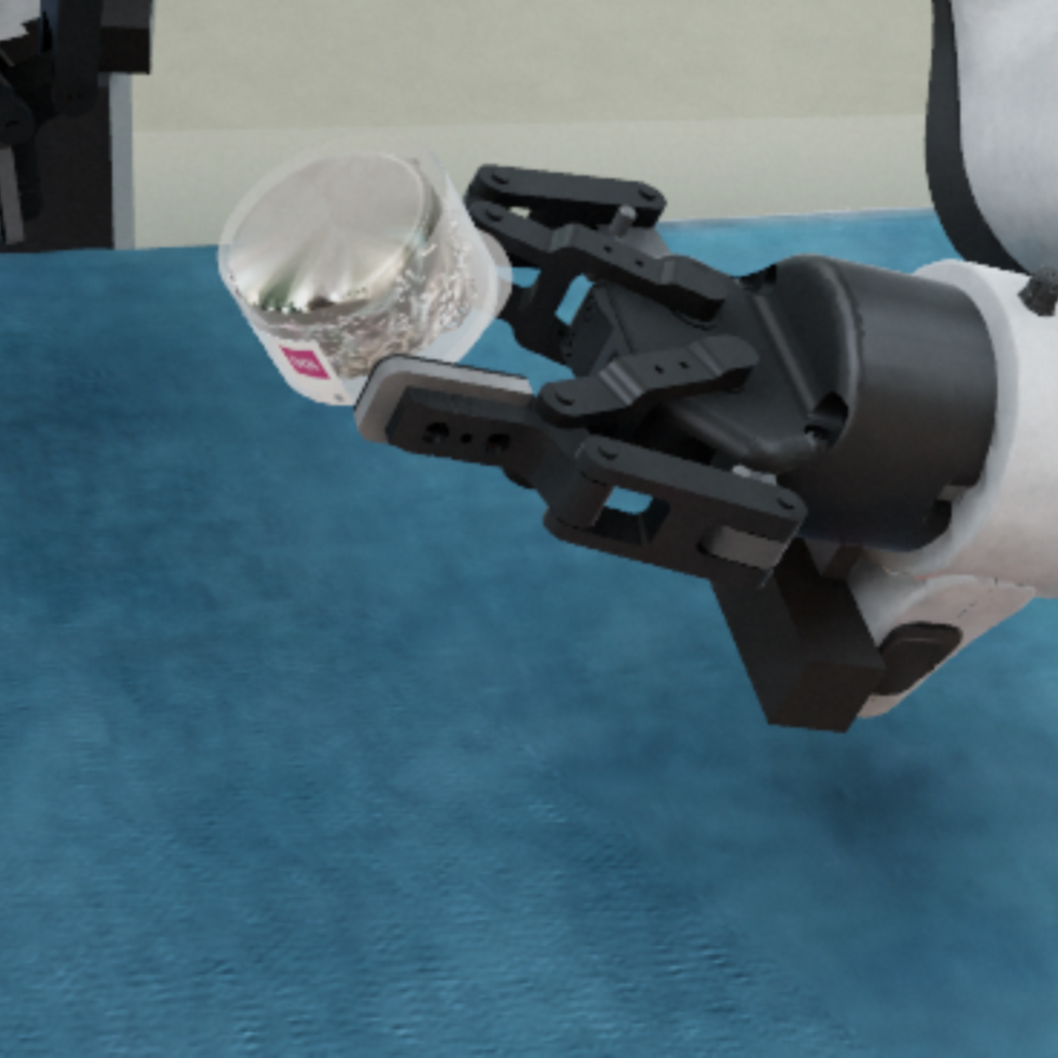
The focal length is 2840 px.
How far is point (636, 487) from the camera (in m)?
0.667
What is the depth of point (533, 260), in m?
0.725
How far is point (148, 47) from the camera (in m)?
1.111
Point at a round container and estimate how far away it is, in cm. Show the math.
Pixel: (332, 240)
Edge pixels: (230, 281), (430, 181)
Apparent size = sqrt((430 - 230)^2 + (281 - 181)^2) = 224 px
True size ≈ 5.2 cm
Depth = focal length * true size / apparent size = 2840 * 5.2 / 224 = 65.9 cm
